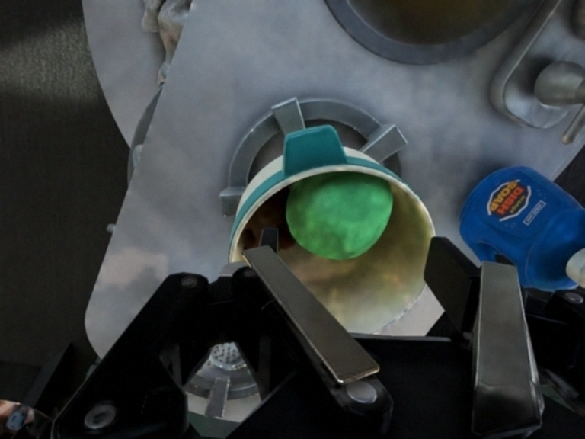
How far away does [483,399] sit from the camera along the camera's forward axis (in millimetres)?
67

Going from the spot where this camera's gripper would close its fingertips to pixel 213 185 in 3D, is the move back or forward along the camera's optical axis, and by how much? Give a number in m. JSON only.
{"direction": "forward", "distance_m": 0.112}

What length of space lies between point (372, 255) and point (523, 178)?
0.392ft

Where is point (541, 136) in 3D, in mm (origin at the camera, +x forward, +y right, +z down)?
(296, 194, -65)

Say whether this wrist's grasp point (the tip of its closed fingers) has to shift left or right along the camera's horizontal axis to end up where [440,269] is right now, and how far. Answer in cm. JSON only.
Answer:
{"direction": "right", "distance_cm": 3.3}

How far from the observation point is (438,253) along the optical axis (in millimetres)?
156

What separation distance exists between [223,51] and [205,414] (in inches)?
12.33

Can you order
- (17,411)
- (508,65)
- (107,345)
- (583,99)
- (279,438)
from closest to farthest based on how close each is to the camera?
(279,438) < (583,99) < (508,65) < (107,345) < (17,411)

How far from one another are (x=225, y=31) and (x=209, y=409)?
318 millimetres

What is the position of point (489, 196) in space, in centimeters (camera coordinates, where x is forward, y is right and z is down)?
(28.3, 14.7, -1.7)

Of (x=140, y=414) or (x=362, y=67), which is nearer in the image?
(x=140, y=414)

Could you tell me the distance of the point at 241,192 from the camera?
0.872 feet

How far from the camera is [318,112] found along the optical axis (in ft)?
0.845

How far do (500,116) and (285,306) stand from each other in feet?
0.882

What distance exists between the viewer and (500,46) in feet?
0.862

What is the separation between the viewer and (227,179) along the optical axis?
28.4cm

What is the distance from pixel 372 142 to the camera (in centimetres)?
25.9

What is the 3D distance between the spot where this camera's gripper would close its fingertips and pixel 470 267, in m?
0.052

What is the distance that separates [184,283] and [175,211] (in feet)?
0.620

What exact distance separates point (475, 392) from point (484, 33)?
26.2 cm

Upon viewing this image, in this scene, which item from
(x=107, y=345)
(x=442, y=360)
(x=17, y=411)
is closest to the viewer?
(x=442, y=360)

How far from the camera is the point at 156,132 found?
0.863 ft

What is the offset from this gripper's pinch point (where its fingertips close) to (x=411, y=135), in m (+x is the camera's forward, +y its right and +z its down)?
(0.112, 0.062, -0.075)

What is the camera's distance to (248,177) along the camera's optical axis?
0.935 feet

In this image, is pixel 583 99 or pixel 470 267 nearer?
pixel 470 267

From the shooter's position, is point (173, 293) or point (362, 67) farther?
point (362, 67)

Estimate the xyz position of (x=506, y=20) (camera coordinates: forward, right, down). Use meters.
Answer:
(0.254, 0.143, -0.132)
